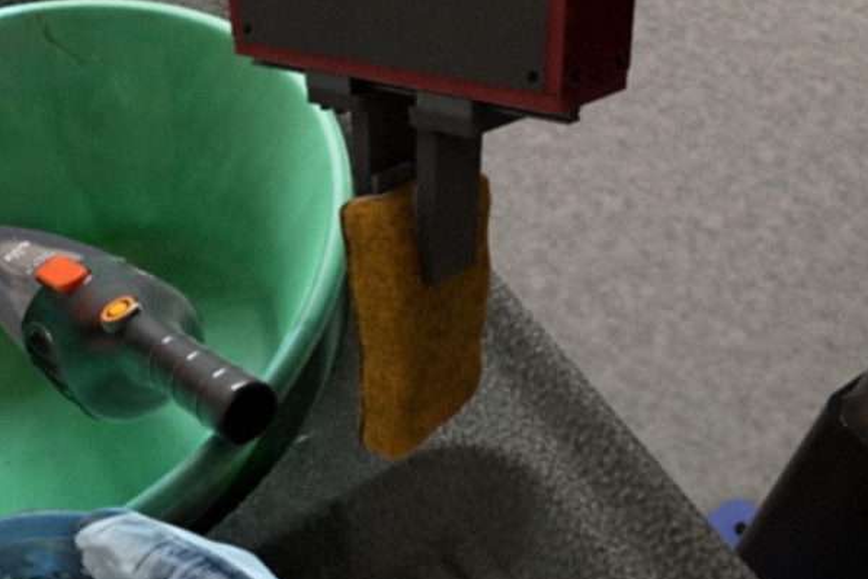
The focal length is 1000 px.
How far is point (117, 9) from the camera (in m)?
0.755
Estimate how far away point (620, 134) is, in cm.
190.8
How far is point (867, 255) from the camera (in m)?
1.743
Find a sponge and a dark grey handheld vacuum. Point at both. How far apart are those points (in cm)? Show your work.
Sponge: at (419, 319), depth ~ 38.0 cm
Dark grey handheld vacuum: at (103, 310), depth ~ 59.3 cm
Difference across the image ~ 19.1 cm
Depth difference = 59.3 - 38.0 = 21.3 cm
Distance = sqrt(difference across the image**2 + depth difference**2) = sqrt(19.1**2 + 21.3**2) = 28.6 cm
